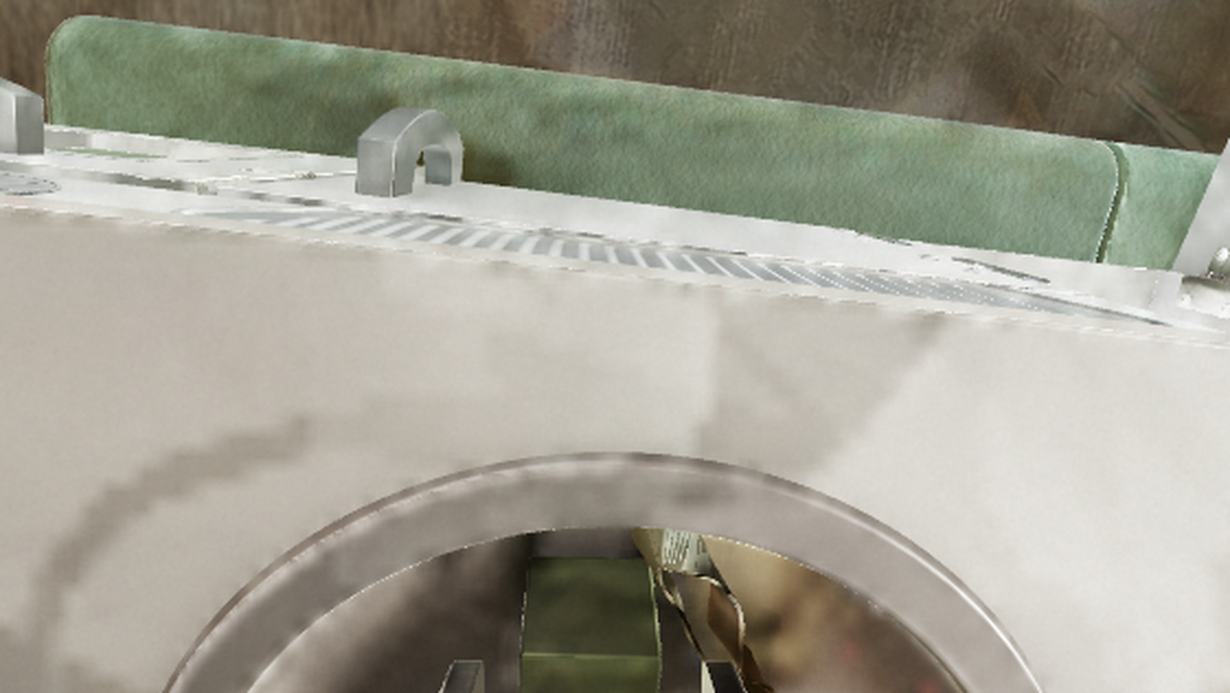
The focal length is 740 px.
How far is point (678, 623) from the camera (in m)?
0.187
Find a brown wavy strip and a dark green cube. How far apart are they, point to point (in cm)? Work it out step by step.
Brown wavy strip: at (680, 544), depth ≈ 15.9 cm
Dark green cube: at (573, 676), depth ≈ 15.2 cm
Offset in the image plane ≈ 3.4 cm
Depth offset = 15.9 - 15.2 = 0.7 cm
Distance = √(offset in the image plane² + depth offset²) = √(3.4² + 0.7²) = 3.5 cm
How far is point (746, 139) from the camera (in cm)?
50.6
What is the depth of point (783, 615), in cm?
17.2
